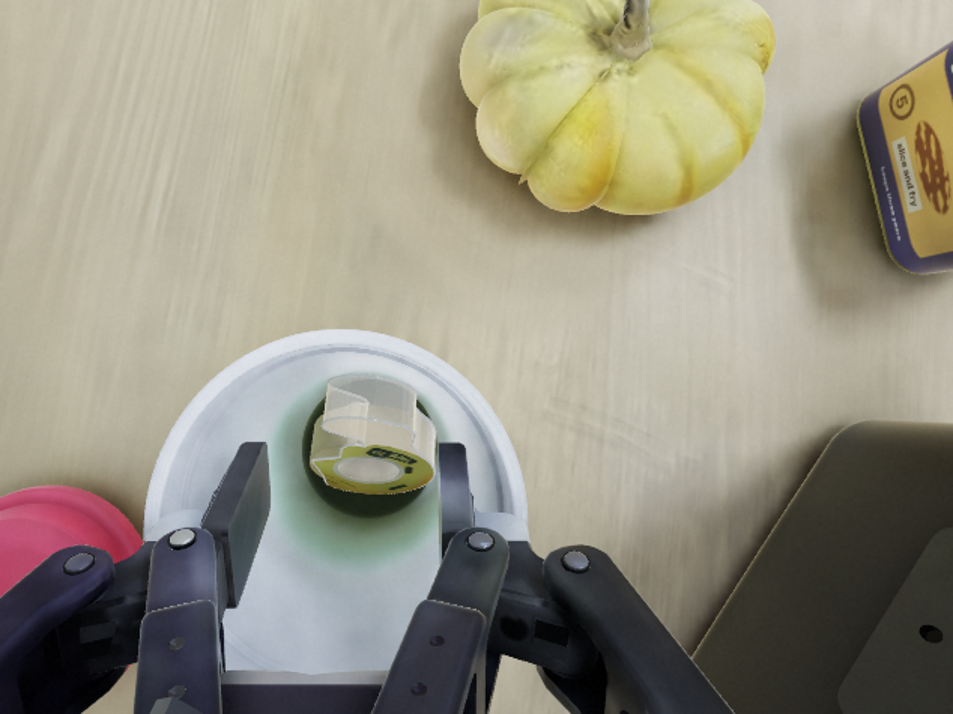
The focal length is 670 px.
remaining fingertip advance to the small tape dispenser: 6.4 cm
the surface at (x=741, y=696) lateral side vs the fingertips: Right
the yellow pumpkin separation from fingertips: 18.7 cm
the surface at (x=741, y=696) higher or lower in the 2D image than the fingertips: Lower
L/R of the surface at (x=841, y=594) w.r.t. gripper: Right
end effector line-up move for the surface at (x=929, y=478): Right 19.7 cm and down 3.3 cm
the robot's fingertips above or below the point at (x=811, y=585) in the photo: Above
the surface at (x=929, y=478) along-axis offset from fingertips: 4.5 cm
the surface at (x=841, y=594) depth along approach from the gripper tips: 3.5 cm
